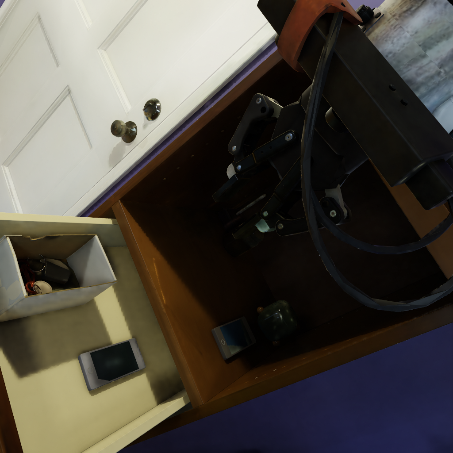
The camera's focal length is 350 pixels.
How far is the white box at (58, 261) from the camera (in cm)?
50.9
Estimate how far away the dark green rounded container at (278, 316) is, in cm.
70.0
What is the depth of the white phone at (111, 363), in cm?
52.0
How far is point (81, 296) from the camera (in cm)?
50.8
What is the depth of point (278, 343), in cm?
69.9
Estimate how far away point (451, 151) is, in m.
0.172
